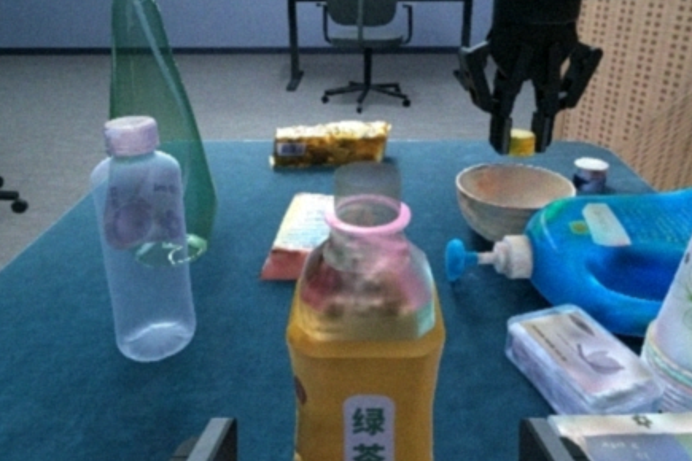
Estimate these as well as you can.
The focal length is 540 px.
forward fingertip travel left to the yellow tea bottle at (344,399): 3.5 cm
move to the clear water bottle at (151,189) in tool frame: left 13.9 cm, then up 6.6 cm, then forward 17.4 cm
EE-frame vertical error the surface at (423,291): up 3.8 cm
